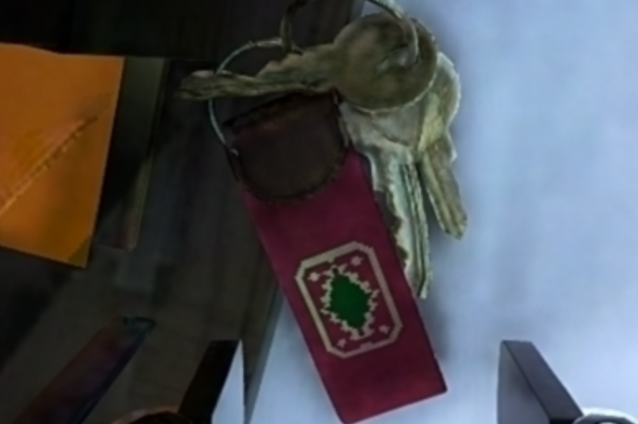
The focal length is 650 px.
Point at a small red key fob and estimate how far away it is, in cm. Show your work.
Location: (364, 276)
Edges: (264, 248), (455, 151)
Size in pixels = √((455 - 264)² + (248 - 151)²) = 214 px
Real size ≈ 5.1 cm
Distance = focal length · real size / size in pixels = 650 · 5.1 / 214 = 15.5 cm
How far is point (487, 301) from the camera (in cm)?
16.7
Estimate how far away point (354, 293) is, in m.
0.155
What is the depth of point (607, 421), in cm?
10.6
